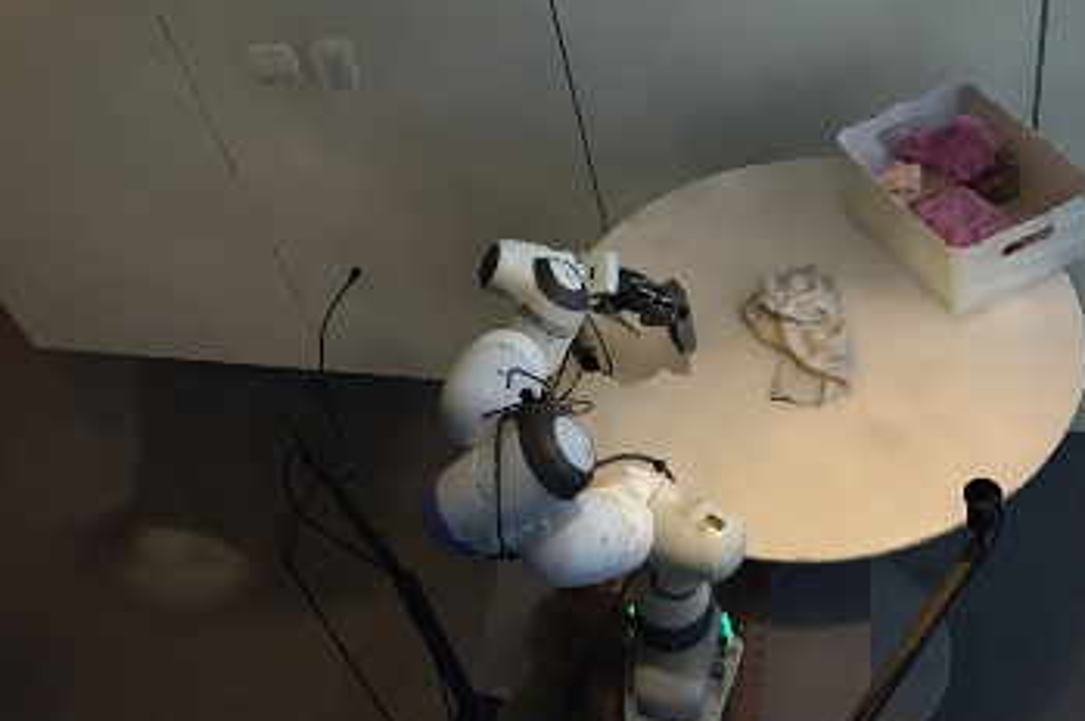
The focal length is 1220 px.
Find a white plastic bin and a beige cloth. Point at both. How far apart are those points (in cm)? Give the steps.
White plastic bin: pixel (949, 271), depth ≈ 199.2 cm
Beige cloth: pixel (822, 337), depth ≈ 203.6 cm
Gap in the image plane ≈ 22.9 cm
Depth gap = 203.6 - 199.2 = 4.4 cm
Distance = √(gap in the image plane² + depth gap²) = √(22.9² + 4.4²) = 23.3 cm
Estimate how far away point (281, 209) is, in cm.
325.3
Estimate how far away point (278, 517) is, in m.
3.37
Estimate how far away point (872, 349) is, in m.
2.04
